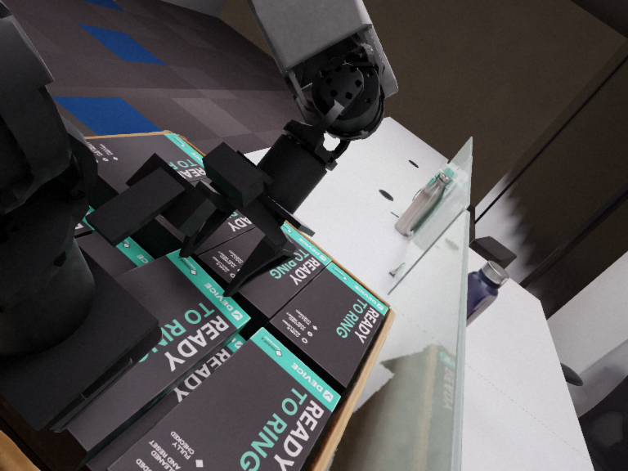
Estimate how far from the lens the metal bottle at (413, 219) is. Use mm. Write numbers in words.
One thousand four hundred seventy-eight millimetres.

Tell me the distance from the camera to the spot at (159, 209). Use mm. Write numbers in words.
Two hundred twenty-eight millimetres.

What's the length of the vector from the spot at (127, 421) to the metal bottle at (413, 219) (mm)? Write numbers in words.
One thousand two hundred eighty-two millimetres.

